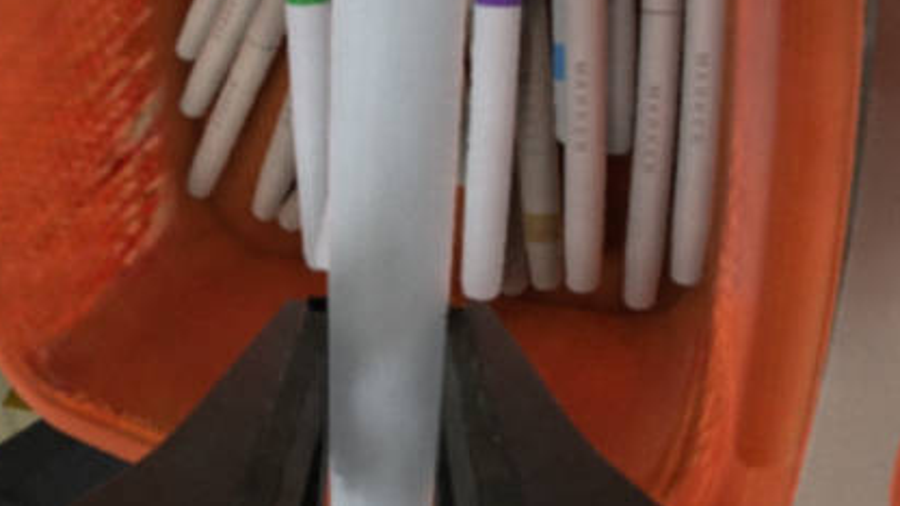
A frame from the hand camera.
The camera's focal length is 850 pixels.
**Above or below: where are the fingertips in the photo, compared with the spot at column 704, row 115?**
Below

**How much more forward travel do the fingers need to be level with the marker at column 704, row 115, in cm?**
Approx. 12.6 centimeters

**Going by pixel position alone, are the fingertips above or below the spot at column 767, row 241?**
Below

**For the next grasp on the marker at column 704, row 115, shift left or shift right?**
Right

